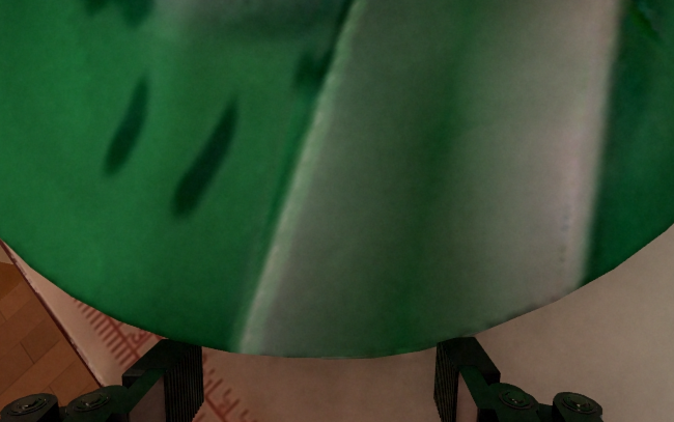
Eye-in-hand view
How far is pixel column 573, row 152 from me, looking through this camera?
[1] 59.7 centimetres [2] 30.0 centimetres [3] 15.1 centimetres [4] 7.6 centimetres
4
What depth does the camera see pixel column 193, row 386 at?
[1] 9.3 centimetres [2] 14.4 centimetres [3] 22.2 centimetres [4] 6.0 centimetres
1
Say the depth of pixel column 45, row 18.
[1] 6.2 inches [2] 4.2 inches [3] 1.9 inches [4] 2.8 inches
2
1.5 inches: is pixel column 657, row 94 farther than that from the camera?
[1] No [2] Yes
2
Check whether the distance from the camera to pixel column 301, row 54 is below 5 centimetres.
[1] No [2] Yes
1
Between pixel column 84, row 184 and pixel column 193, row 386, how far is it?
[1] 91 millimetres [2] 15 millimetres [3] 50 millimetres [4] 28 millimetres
3
